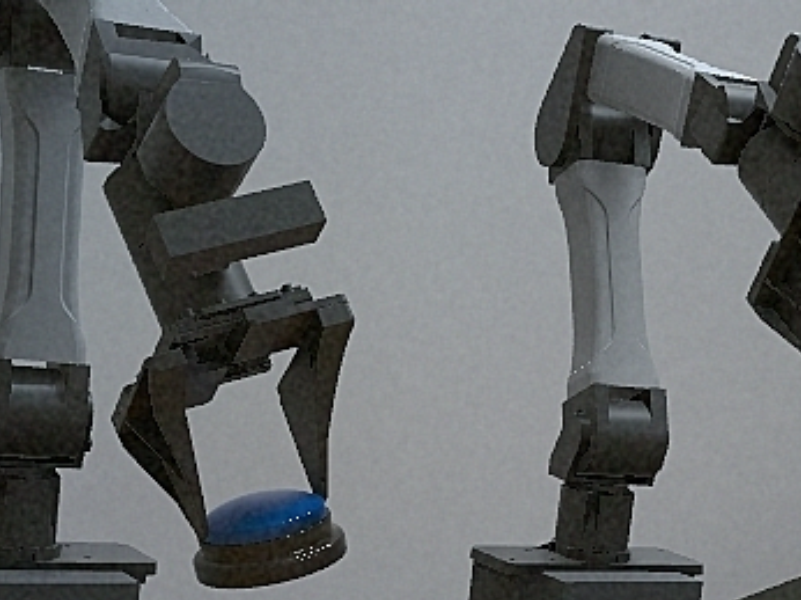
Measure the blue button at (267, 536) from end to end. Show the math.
True span ≈ 8.2 cm
Opposite edges: (197, 551), (337, 523)
Span in the image = √((337 - 197)² + (551 - 523)²) = 143 px
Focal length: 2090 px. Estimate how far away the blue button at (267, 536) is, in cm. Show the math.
Depth = focal length × true span / span in the image = 2090 × 8.2 / 143 = 119.8 cm
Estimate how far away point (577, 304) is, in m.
1.749
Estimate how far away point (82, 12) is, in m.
1.266
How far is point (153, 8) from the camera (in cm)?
125.9
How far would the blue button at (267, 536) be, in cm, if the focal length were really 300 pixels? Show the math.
Depth = focal length × true span / span in the image = 300 × 8.2 / 143 = 17.2 cm
